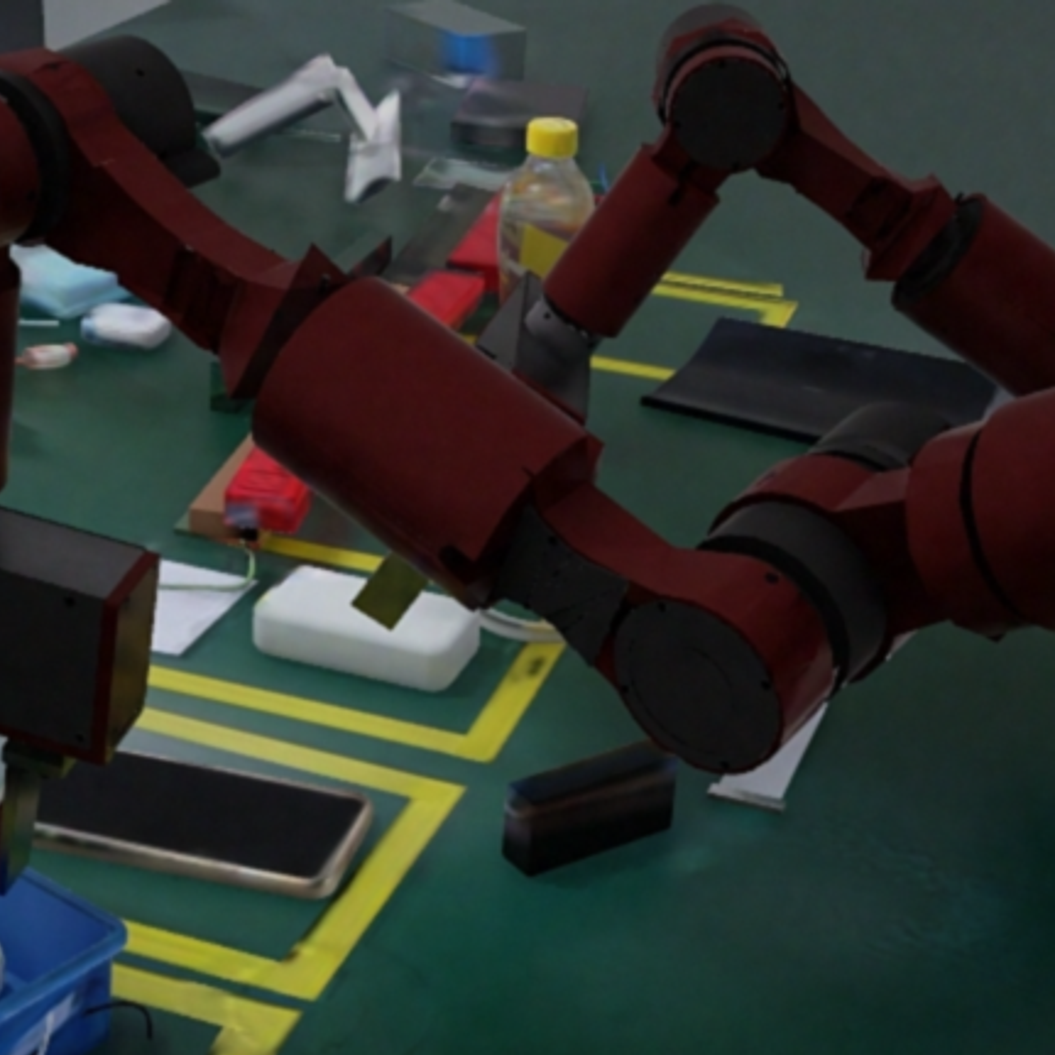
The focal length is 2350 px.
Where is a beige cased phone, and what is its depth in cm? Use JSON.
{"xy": [101, 826], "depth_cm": 112.0}
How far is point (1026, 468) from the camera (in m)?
0.68
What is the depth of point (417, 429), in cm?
74.4
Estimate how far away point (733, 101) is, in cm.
110.1
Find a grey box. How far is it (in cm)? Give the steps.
Position in the image: (461, 50)
Opposite edges: (384, 18), (523, 70)
Size in pixels = √((523 − 384)² + (70 − 18)²) = 148 px
True size ≈ 16.2 cm
Distance from the camera = focal length × true size ÷ size in pixels = 2350 × 16.2 ÷ 148 = 257.2 cm
